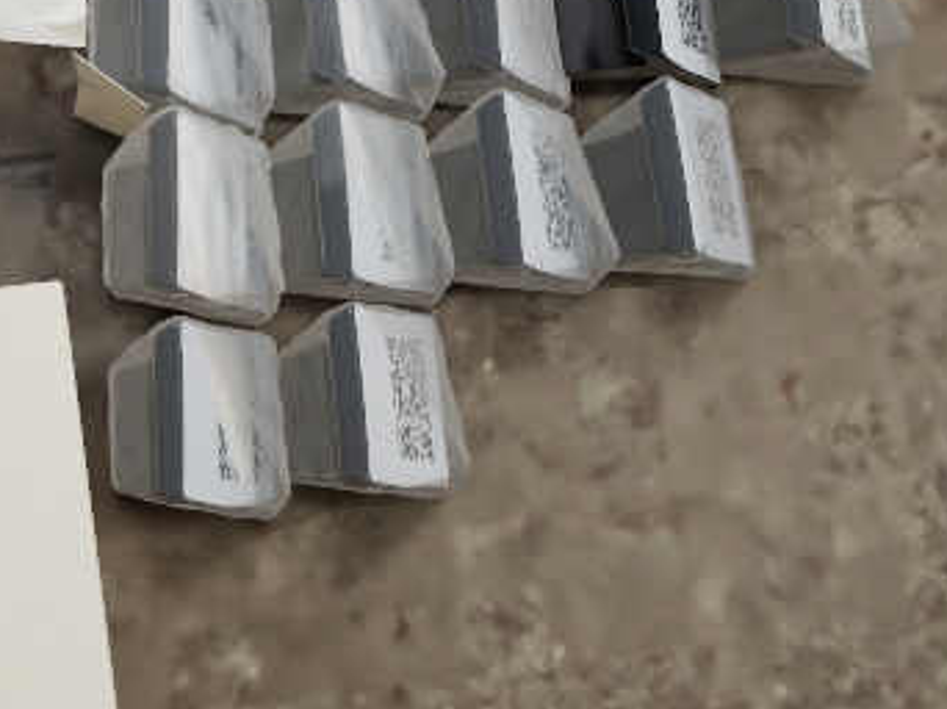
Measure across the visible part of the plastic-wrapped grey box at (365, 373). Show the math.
Real size ≈ 10.1 cm
Opposite edges: (356, 301), (382, 492)
Size in the image = √((382 - 356)² + (492 - 301)²) = 193 px
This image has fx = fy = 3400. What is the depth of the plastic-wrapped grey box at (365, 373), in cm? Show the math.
Distance from the camera = focal length × real size / size in the image = 3400 × 10.1 / 193 = 177.9 cm
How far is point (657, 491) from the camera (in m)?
1.926
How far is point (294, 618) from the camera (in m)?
1.914
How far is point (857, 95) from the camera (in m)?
1.966
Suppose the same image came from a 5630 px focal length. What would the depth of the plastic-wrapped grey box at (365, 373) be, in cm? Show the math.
Distance from the camera = focal length × real size / size in the image = 5630 × 10.1 / 193 = 294.6 cm
